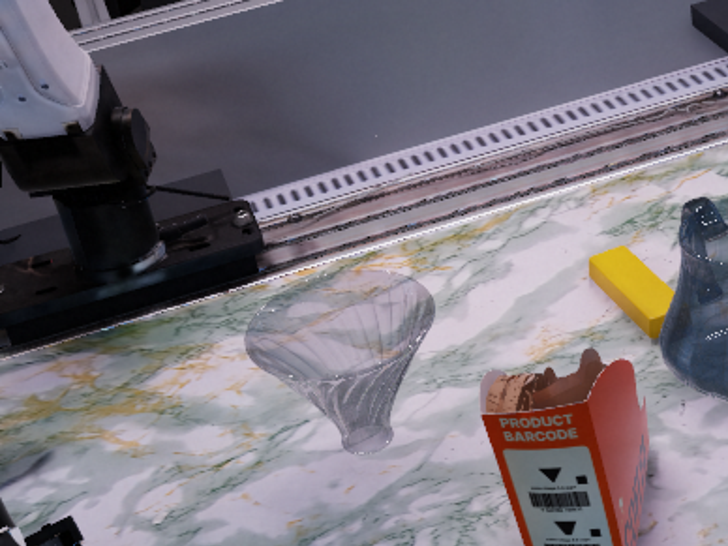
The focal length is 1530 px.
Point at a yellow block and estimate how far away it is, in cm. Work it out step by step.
Location: (655, 295)
Edges: (617, 303), (650, 270)
Apparent size = √((650 - 617)² + (303 - 270)²) = 47 px
Real size ≈ 3.2 cm
Distance from the camera = focal length × real size / apparent size = 1530 × 3.2 / 47 = 104.2 cm
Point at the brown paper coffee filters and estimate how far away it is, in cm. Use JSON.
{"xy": [548, 394], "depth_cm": 75.3}
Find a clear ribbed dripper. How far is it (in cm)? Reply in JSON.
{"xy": [348, 361], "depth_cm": 91.9}
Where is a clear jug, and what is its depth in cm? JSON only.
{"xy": [713, 340], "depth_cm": 87.3}
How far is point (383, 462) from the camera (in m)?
0.904
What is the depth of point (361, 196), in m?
1.172
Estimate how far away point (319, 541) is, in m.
0.854
